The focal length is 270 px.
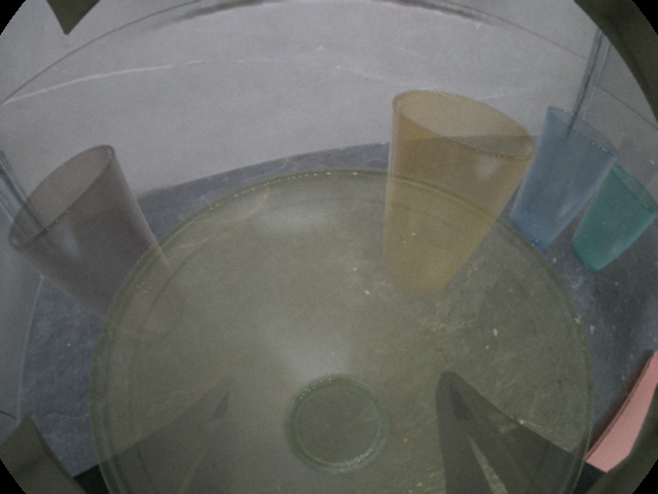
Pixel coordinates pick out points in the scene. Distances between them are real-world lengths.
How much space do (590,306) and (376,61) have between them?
397 mm

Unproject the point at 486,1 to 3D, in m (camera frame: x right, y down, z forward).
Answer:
(0.243, -0.377, 0.239)

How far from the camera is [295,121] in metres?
0.33

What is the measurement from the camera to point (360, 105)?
33.9 centimetres

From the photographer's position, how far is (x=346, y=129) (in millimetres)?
358

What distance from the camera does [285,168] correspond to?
0.33m

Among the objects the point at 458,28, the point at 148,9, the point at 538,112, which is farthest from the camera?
the point at 538,112

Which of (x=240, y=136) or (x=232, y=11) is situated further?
(x=240, y=136)

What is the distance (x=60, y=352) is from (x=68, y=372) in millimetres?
29

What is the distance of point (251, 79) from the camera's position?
27.3 cm

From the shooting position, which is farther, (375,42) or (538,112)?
(538,112)

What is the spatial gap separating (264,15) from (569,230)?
46.3 centimetres

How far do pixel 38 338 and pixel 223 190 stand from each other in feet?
0.98

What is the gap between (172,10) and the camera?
176 mm

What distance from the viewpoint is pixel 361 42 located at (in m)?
0.27

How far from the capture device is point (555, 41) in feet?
0.97

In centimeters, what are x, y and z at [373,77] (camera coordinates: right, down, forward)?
(6.1, -23.0, 31.4)
